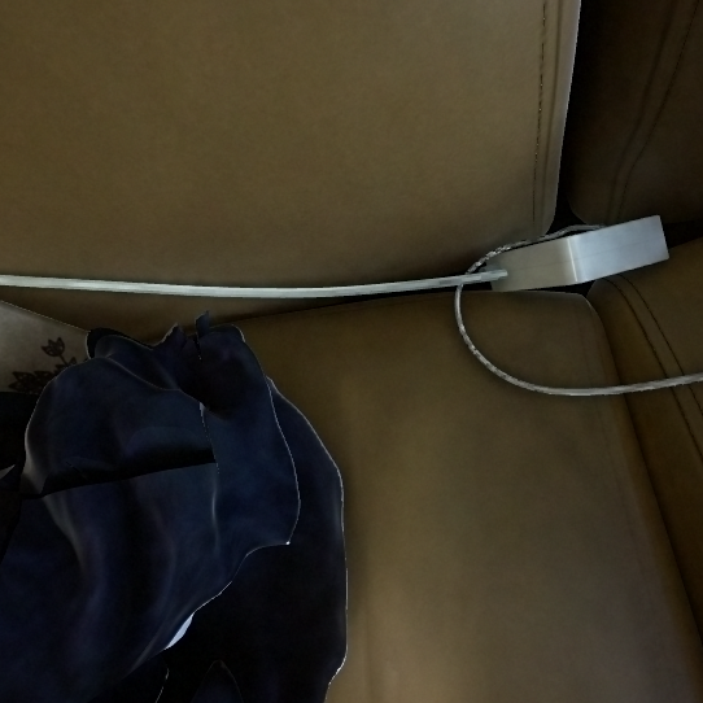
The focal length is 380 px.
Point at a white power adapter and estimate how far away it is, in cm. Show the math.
Location: (563, 261)
Opposite edges: (567, 236), (579, 284)
Size in pixels = sqrt((579 - 567)^2 + (284 - 236)^2) = 49 px
Physical size: about 2.8 cm
Distance from the camera = focal length * physical size / size in pixels = 380 * 2.8 / 49 = 21.7 cm
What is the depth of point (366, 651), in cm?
19.7
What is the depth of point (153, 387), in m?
0.147
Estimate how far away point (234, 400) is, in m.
0.181
